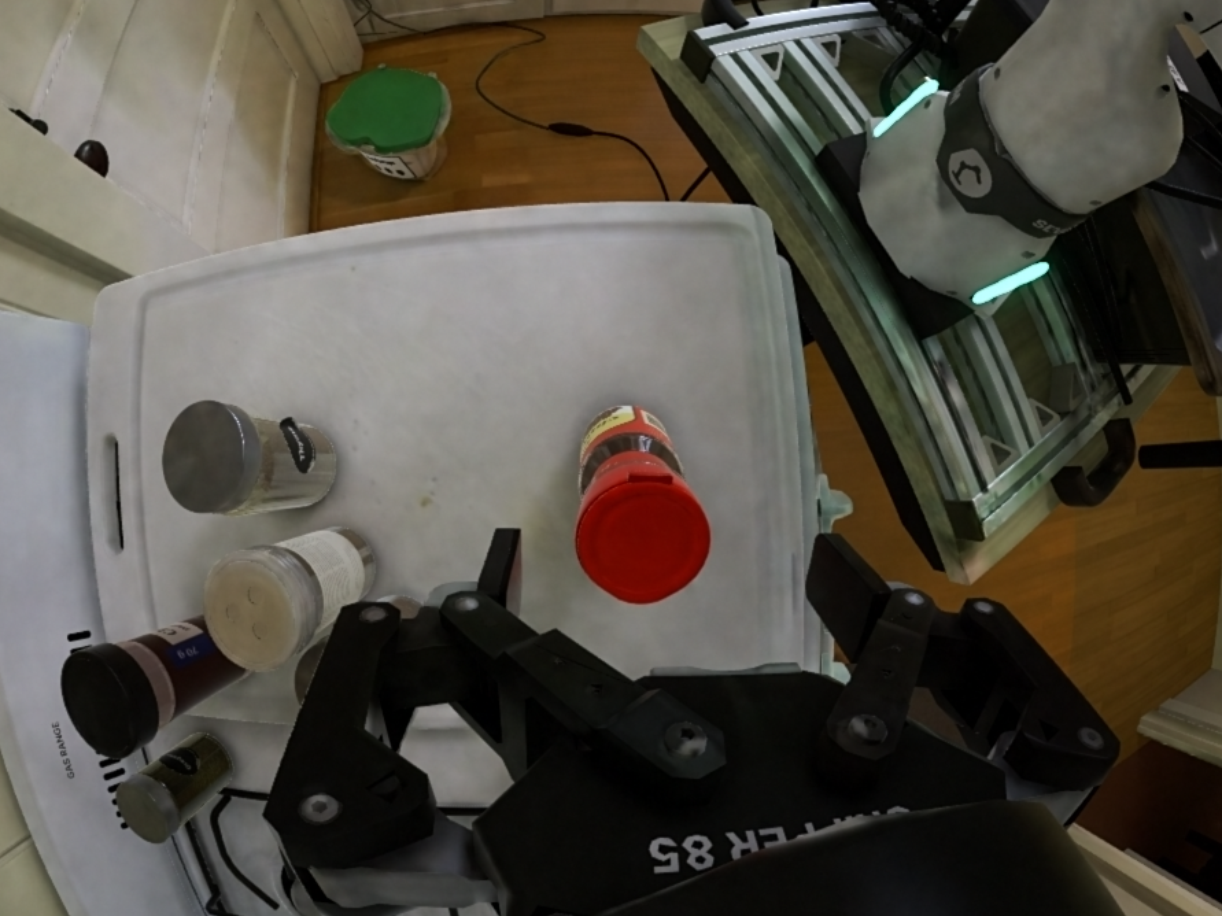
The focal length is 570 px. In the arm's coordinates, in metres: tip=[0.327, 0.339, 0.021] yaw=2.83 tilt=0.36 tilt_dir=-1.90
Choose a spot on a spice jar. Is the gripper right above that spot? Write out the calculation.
Spice jar: pixel (202, 761)
Where the gripper would land: (659, 538)
Gap right in the picture ~ -0.273 m
Gap up in the picture ~ -0.174 m
Picture right, in the arm's axes = (cos(yaw), sin(yaw)) = (cos(2.83), sin(2.83)) = (-0.952, 0.307)
Picture up, in the arm's axes = (-sin(yaw), cos(yaw)) = (-0.307, -0.952)
Move = gap right * picture right + gap up * picture up = -0.273 * (-0.952, 0.307) + (-0.174) * (-0.307, -0.952) = (0.313, 0.082) m
New position = tip + move = (0.327, 0.339) + (0.313, 0.082) = (0.640, 0.421) m
Length of the move = sqrt(0.313**2 + 0.082**2) = 0.324 m
Lined up (within 0.02 m)? 0.324 >= 0.02, so no
